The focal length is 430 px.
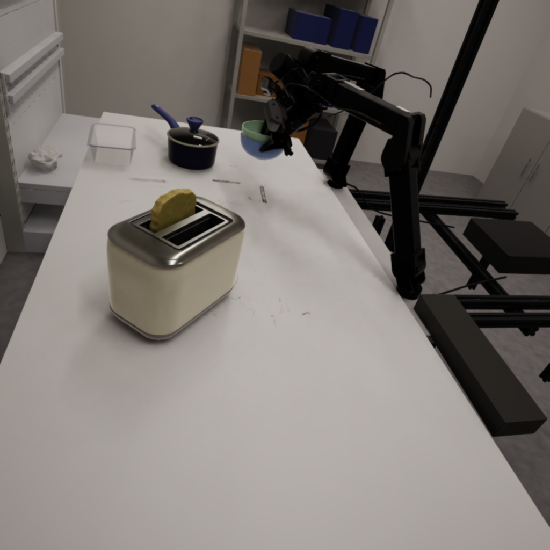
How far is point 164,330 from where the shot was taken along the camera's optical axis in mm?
738

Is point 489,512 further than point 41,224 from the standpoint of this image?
No

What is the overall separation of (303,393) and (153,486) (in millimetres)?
283

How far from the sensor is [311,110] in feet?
3.460

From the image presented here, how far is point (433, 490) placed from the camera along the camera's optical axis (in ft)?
2.099

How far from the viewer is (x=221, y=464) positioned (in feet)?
1.989

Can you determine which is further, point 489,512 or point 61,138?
point 61,138

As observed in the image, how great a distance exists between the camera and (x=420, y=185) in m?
1.223

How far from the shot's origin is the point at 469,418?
769 millimetres

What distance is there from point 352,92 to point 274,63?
346mm

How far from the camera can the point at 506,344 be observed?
2.226 m

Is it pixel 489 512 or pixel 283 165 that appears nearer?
pixel 489 512

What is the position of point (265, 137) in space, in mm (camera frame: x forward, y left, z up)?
(1157, 27, 373)

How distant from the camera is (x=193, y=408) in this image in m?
0.671

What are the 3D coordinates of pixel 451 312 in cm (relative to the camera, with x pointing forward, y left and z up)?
(95.6, -39.8, -8.4)

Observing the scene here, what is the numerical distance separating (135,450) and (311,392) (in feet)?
0.990

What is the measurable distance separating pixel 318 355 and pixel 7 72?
1680mm
